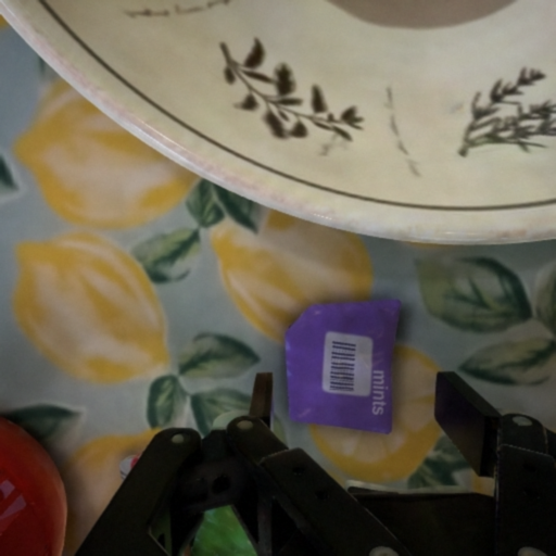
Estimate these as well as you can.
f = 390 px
From the camera's viewpoint, the farther of the point at (424,342) and the point at (355,147) is the point at (424,342).
The small purple packet at (349,394) has a depth from the camera of 18.7cm.
Looking through the camera, the point at (213,20) is about 14.5cm away.
The point at (415,186) has a depth from the camera of 12.3cm.
The point at (529,539) is at a depth of 7.0cm.
